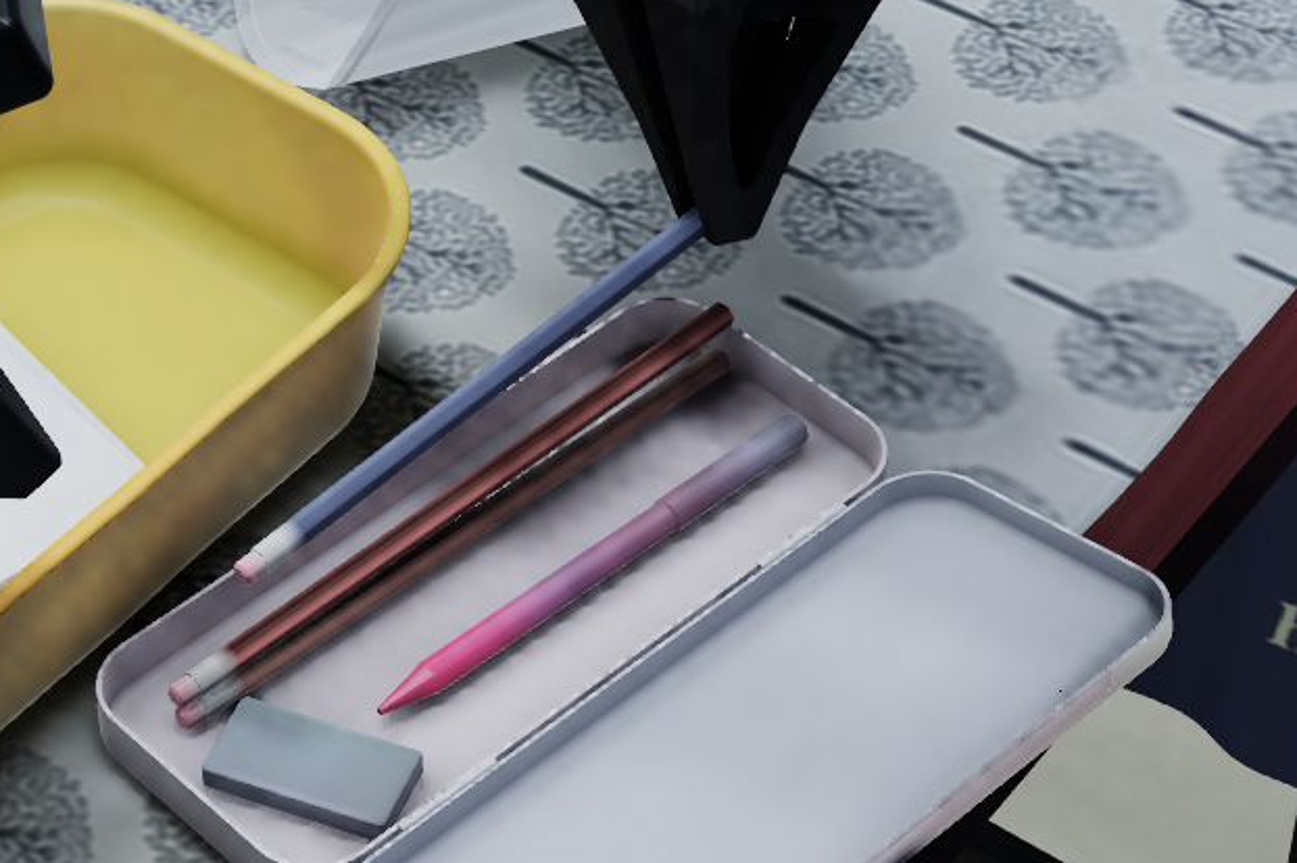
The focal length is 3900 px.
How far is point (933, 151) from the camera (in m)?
1.106
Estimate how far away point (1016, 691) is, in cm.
92.6
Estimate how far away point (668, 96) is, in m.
0.958
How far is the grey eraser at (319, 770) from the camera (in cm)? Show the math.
Physical size: about 4.9 cm
Edge pixels: (217, 737), (408, 799)
Apparent size = sqrt((408 - 217)^2 + (799 - 737)^2) = 201 px
Distance from the camera = focal length * physical size / apparent size = 3900 * 4.9 / 201 = 95.1 cm
